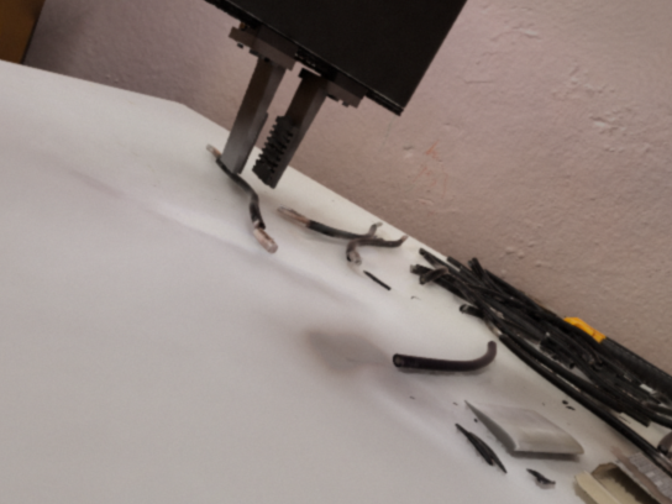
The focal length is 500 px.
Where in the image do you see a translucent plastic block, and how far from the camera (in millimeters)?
(541, 439), 178 millimeters

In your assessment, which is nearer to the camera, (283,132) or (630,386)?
(283,132)

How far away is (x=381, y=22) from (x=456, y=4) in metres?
0.051

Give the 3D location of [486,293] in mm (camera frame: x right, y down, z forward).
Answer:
(111, 31, 367)

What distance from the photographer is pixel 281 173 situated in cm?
30.1

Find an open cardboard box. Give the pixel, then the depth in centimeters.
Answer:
(624,500), 17.5 centimeters

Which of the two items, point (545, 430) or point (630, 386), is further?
point (630, 386)

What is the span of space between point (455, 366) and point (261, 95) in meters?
0.174

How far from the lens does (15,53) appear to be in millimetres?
450

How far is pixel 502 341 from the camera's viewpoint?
0.942ft

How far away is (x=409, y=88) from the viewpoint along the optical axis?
0.303m

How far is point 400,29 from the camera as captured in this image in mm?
281

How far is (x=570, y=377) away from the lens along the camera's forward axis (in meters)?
0.276

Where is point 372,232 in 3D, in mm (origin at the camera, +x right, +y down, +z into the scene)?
(27, -14, 363)

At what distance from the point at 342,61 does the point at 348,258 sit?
0.357 feet

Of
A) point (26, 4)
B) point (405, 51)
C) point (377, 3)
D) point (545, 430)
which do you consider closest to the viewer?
point (545, 430)

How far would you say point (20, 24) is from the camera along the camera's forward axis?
439mm

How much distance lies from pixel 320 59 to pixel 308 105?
1.05 inches

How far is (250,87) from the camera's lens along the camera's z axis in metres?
0.287
